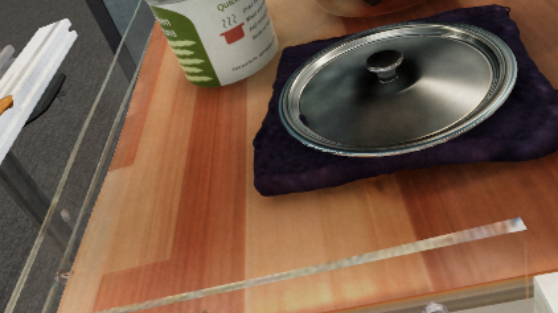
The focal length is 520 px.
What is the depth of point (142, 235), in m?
0.215
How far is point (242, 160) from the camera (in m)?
0.231
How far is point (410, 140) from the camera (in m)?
0.183
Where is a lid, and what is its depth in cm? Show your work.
Location: (355, 115)
Opposite edges: (279, 112), (516, 64)
Size in pixels = √((516 − 279)² + (112 − 64)²) = 242 px
Physical size ≈ 9.2 cm
Distance from the camera = focal length × physical size ÷ size in pixels = 520 × 9.2 ÷ 242 = 19.8 cm
